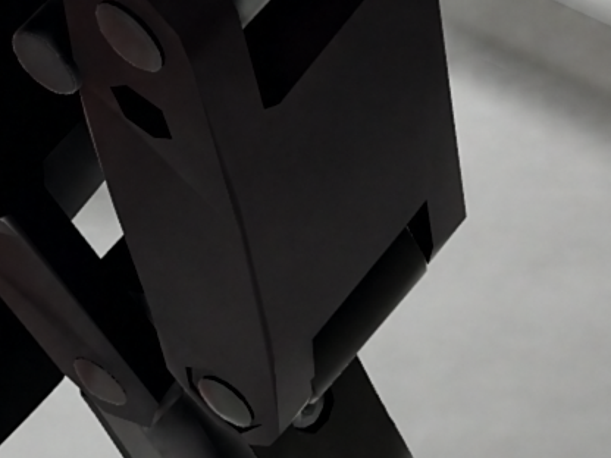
In this image, the depth of the spot at (376, 148) is roughly 234mm.
In this image, the depth of the spot at (82, 184) is roughly 261mm.
In this image, the depth of the spot at (160, 454) is roughly 273mm.
In this image, the depth of the spot at (27, 382) is roughly 326mm.
